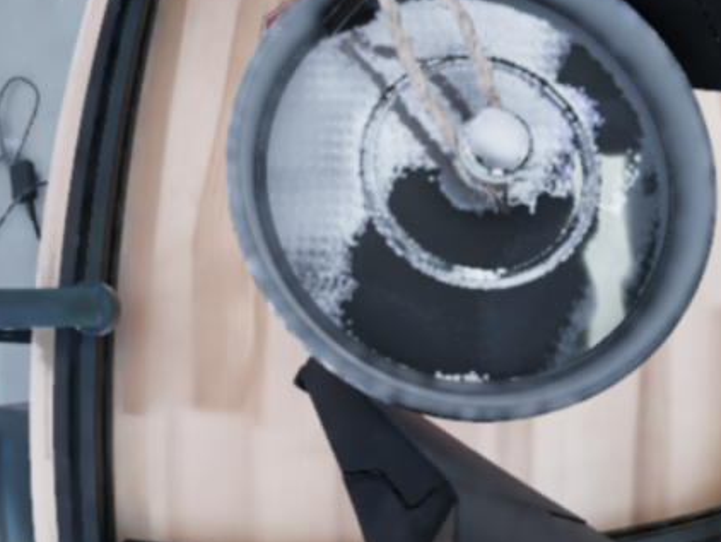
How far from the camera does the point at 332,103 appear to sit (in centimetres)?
8.6

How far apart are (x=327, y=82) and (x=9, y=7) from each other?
4.792 ft

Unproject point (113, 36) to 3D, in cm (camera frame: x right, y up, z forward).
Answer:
(-11.6, 10.5, 23.3)

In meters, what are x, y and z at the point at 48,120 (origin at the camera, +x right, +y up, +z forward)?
(-0.677, 0.302, 1.079)

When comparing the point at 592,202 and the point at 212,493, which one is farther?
the point at 212,493

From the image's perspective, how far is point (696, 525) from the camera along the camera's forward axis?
0.207m

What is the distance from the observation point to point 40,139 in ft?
3.523

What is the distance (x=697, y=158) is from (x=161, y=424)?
0.218 meters

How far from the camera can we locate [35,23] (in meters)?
1.107

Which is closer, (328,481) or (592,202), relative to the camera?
(592,202)

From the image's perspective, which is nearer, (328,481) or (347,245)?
(347,245)

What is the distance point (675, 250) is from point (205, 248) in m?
0.193

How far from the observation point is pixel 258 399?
23.0 centimetres

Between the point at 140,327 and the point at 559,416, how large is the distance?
0.181 metres

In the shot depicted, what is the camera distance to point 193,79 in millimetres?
247

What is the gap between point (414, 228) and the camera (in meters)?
0.083

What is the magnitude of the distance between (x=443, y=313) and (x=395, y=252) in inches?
0.44

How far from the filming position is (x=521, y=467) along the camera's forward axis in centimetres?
22.9

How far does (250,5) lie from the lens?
0.253 meters

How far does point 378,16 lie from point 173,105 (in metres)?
0.183

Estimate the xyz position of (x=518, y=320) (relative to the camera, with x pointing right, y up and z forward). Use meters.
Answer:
(0.023, -0.008, 0.082)
